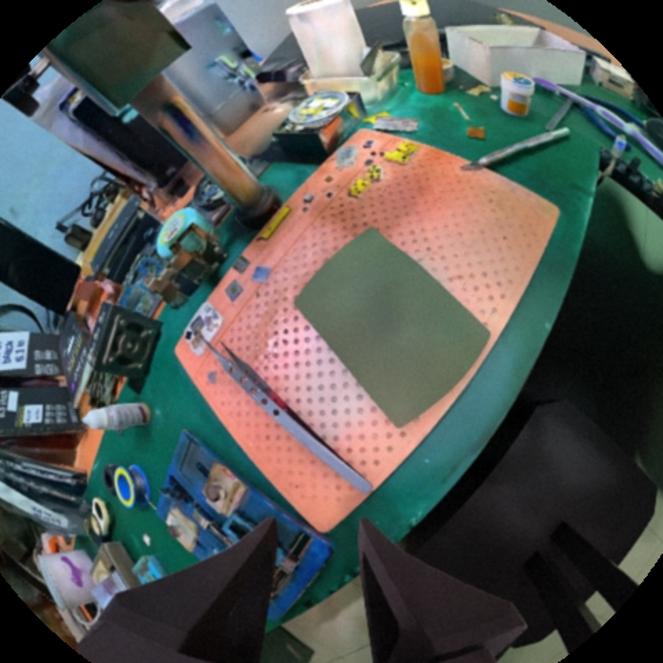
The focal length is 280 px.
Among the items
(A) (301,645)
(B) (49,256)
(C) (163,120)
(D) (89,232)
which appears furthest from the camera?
(A) (301,645)

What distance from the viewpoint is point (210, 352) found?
0.186 meters

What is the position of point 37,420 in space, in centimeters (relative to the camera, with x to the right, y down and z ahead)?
(-36.5, 11.0, 19.1)

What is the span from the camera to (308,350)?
0.161 m

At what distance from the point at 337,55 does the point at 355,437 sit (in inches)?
12.26

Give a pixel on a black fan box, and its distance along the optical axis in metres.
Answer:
(127, 341), 0.185 metres

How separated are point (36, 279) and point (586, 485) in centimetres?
108.4

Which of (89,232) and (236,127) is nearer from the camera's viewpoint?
(236,127)

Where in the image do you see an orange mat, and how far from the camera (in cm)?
(511, 232), 13.7 cm

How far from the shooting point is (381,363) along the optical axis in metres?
0.144

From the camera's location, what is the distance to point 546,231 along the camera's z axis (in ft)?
0.425

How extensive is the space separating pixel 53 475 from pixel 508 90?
2.058ft

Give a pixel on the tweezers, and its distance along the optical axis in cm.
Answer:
(350,473), 13.1 cm

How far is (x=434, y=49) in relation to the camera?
14.1cm

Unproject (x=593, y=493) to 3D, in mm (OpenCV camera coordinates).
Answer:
(639, 387, 370)

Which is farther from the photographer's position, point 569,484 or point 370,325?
point 569,484

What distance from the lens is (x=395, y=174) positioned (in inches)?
6.86

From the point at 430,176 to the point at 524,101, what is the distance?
0.136 meters

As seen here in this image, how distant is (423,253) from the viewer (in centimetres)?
15.3

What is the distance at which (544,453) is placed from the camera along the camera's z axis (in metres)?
0.455
